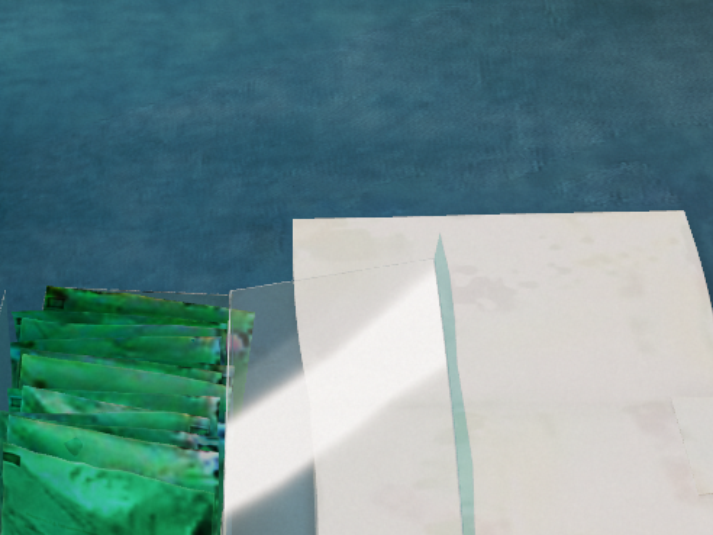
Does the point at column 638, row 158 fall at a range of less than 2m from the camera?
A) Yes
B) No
A) Yes

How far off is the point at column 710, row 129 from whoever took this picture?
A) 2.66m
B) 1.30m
B) 1.30m

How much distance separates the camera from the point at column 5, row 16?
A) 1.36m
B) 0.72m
A) 1.36m

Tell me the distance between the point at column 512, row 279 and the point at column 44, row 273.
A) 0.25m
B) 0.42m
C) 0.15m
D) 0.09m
A) 0.25m

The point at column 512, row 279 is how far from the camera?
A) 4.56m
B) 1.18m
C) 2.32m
B) 1.18m

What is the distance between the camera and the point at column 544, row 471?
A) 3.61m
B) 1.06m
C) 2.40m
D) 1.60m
B) 1.06m

